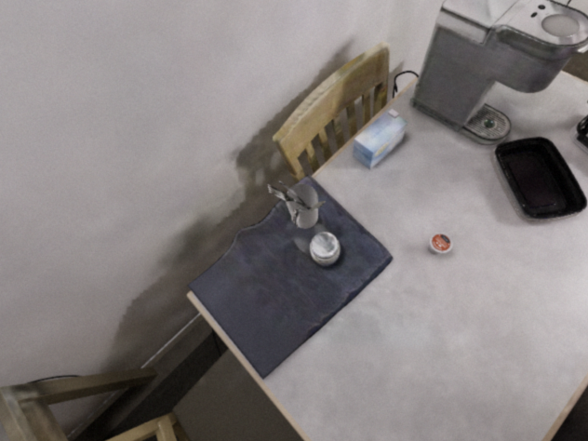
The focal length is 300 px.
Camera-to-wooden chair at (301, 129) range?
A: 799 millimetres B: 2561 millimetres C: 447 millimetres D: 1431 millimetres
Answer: A
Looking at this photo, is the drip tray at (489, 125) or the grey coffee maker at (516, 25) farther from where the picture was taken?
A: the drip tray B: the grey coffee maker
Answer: A
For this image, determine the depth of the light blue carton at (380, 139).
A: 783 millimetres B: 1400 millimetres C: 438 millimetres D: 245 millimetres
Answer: A
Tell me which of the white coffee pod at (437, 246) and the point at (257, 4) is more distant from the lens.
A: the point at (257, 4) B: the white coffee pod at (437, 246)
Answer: B
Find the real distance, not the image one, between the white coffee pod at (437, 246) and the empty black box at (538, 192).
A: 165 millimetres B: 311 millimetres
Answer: B
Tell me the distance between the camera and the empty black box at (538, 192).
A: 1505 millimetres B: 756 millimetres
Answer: B
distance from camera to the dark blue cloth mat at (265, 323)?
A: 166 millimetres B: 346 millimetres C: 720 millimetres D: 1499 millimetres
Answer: C
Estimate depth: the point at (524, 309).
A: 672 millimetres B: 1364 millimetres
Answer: A
